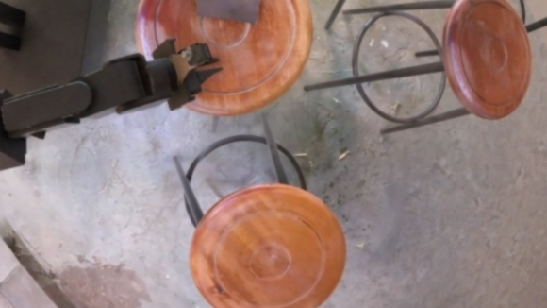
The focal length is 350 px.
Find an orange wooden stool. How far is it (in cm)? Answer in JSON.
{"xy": [293, 248], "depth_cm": 65.4}
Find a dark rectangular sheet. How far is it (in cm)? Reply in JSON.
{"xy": [229, 3], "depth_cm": 61.8}
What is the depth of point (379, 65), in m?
1.433
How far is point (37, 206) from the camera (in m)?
1.371
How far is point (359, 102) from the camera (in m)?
1.438
